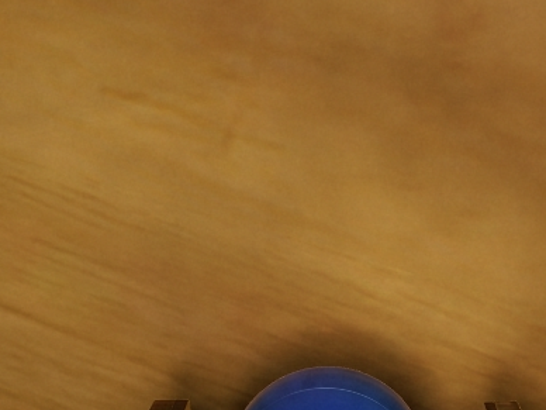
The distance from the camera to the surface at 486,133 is 17 cm.
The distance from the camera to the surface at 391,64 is 17 cm.
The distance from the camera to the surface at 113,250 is 18 cm.
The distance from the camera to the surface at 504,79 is 17 cm.
